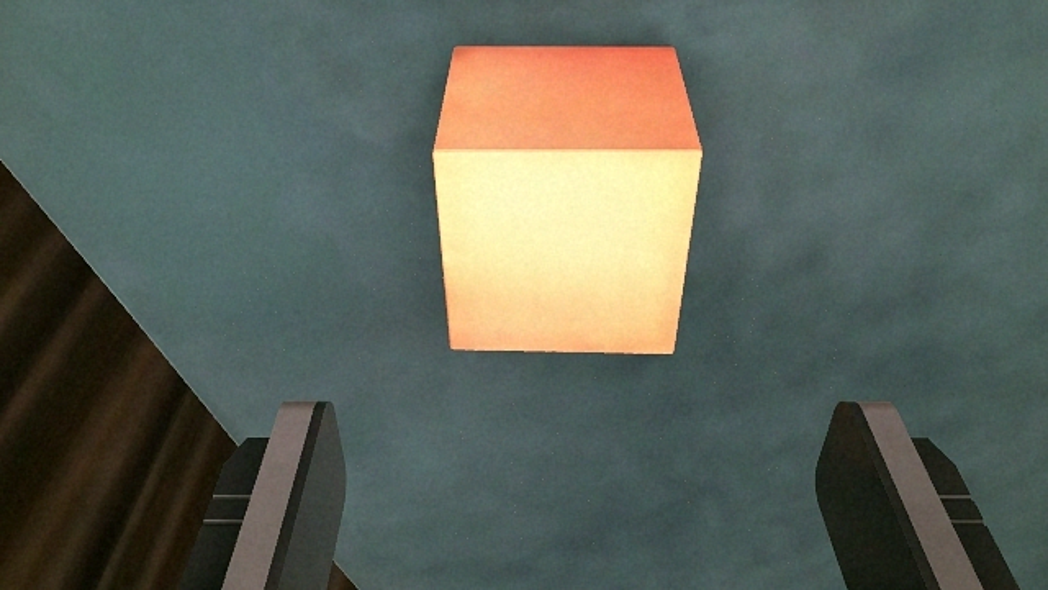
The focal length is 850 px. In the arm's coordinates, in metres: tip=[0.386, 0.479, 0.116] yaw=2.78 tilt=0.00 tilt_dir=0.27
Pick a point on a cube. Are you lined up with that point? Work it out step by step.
Cube: pixel (529, 222)
Going straight down, the gripper lands at: (569, 254)
Offset right in the image ≈ -0.008 m
Offset up in the image ≈ 0.008 m
Image right, in the arm's axes = (cos(yaw), sin(yaw)) = (cos(2.78), sin(2.78)) = (-0.935, 0.354)
Image up, in the arm's axes = (-sin(yaw), cos(yaw)) = (-0.354, -0.935)
Move = offset right * image right + offset up * image up = -0.008 * (-0.935, 0.354) + 0.008 * (-0.354, -0.935) = (0.005, -0.010) m
Goal = tip + move = (0.386, 0.479) + (0.005, -0.010) = (0.391, 0.469) m
Distance to move = sqrt(0.005^2 + (-0.010)^2) = 0.011 m
Lined up (within 0.02 m)? 0.011 < 0.02, so yes
